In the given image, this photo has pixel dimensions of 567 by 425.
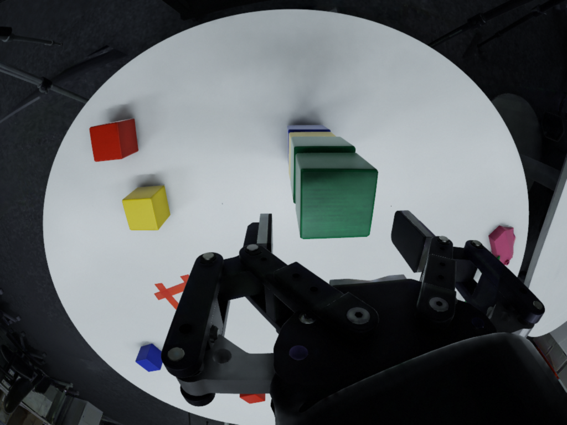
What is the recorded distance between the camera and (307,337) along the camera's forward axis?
71 millimetres

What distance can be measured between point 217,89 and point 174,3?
0.647 meters

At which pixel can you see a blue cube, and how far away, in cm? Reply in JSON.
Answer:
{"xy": [146, 356], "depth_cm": 49.2}

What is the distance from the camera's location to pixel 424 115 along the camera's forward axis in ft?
1.082

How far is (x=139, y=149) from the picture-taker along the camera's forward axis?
340 millimetres

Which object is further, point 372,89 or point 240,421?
point 240,421

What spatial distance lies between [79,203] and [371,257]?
52.2 centimetres

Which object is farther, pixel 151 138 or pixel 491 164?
pixel 491 164

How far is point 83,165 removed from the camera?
1.129 feet

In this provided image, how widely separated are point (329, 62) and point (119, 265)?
487 millimetres

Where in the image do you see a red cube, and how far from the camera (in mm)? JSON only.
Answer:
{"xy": [104, 141], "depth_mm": 283}

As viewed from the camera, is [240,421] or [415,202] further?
[240,421]

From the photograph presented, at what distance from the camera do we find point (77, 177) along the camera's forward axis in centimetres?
35.2

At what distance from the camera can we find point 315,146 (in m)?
0.201

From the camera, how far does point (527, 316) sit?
0.212 ft

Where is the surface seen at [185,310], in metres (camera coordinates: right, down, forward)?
(-0.032, 0.032, 0.078)

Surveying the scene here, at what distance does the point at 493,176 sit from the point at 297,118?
1.207ft

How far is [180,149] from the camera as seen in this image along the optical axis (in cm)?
34.4

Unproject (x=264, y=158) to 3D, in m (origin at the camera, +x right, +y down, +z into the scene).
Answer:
(-0.025, -0.073, 0.355)

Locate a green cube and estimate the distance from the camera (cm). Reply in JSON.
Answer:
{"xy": [333, 191], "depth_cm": 16.3}
